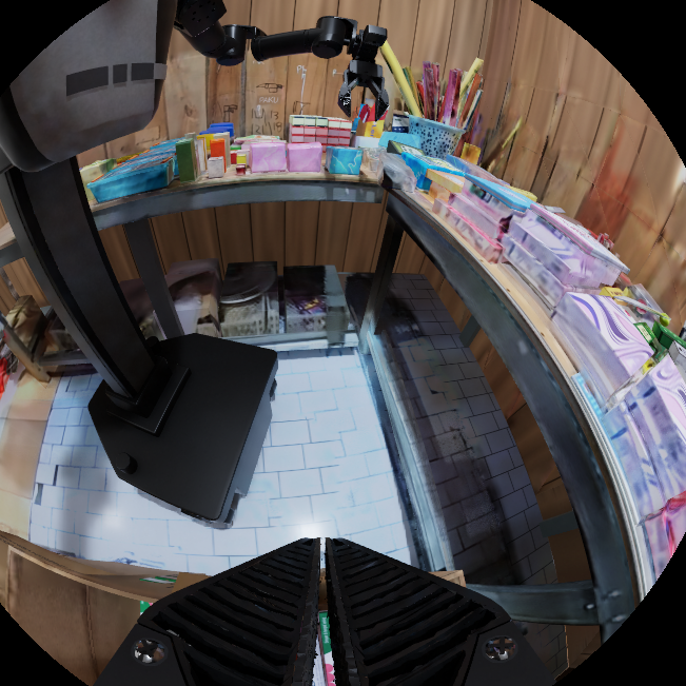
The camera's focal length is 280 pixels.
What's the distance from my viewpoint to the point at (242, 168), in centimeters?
62.0cm

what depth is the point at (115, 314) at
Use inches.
19.5in

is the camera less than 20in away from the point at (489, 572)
No

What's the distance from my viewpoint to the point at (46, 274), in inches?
11.4in

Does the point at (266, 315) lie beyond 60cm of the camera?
Yes

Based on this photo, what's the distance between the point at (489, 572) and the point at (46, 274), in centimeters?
154.8cm

